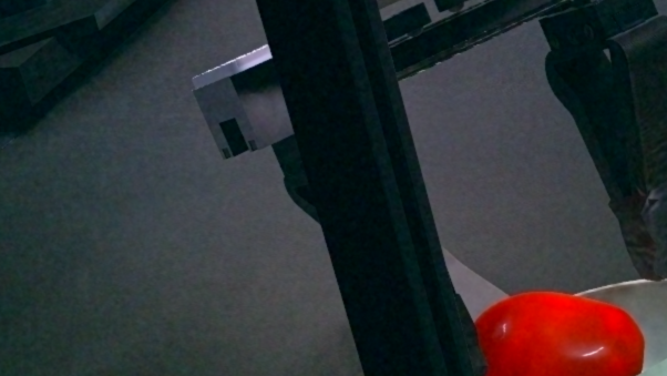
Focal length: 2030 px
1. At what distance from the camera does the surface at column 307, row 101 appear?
46.5 cm.
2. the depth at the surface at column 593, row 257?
75.4 cm.
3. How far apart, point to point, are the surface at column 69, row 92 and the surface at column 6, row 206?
12.5 cm.
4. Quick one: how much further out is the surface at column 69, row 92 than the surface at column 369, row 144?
57.7 cm.
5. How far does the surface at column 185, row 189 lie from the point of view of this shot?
89.8 cm.
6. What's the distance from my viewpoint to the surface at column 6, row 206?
93.0 cm.
